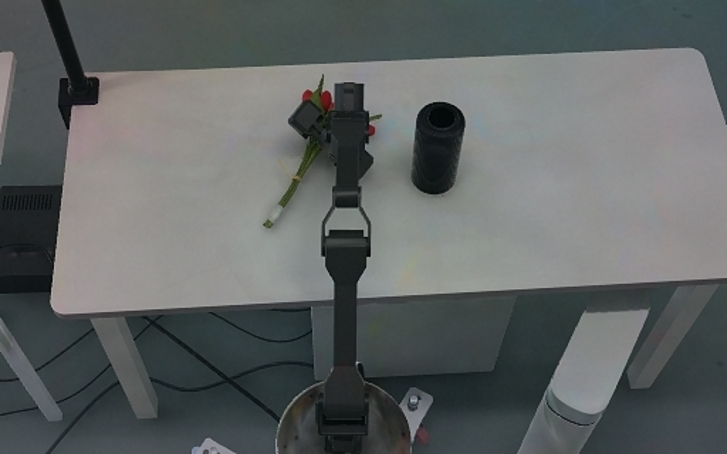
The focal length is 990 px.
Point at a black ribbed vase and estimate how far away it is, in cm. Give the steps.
Position in the image: (430, 153)
Edge pixels: (413, 145), (461, 151)
Size in the image = sqrt((461 - 413)^2 + (151 - 145)^2) = 48 px
Real size ≈ 9.3 cm
Distance = focal length * real size / size in the image = 990 * 9.3 / 48 = 191.8 cm
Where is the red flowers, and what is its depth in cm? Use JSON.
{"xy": [313, 151], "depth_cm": 203.1}
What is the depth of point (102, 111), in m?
2.120
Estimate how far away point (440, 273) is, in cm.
192.8
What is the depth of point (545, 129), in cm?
211.8
